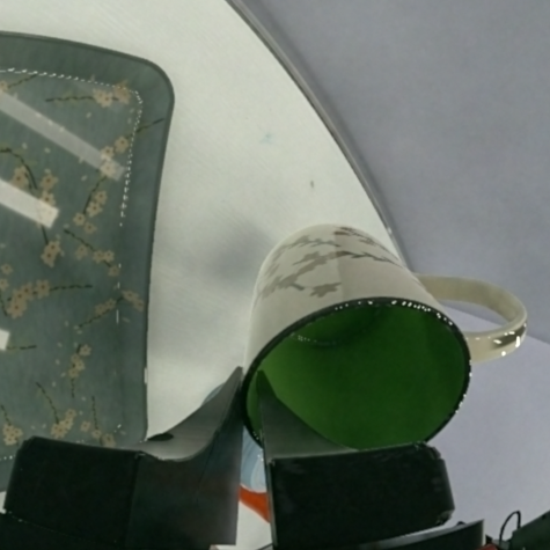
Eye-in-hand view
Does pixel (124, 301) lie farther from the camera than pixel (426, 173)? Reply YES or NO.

NO

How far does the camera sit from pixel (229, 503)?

Approximately 8.2 cm.

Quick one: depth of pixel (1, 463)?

14.4 cm from the camera.

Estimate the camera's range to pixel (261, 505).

I'd say 31.2 cm.

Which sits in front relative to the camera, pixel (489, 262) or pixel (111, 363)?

The nearer one is pixel (111, 363).

